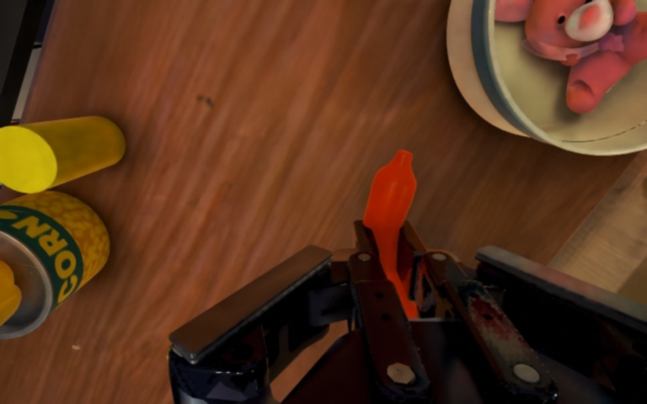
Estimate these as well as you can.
How far left or right of the fingertips is the tin can at pixel (64, 256)? Answer: The sideways correction needed to align the end effector with the tin can at pixel (64, 256) is 166 millimetres left.
How much more must the gripper move forward for its fingers to be level with the tin can at pixel (64, 256)? Answer: Along the tool axis, the tin can at pixel (64, 256) sits beyond the tool tip by 11 millimetres.
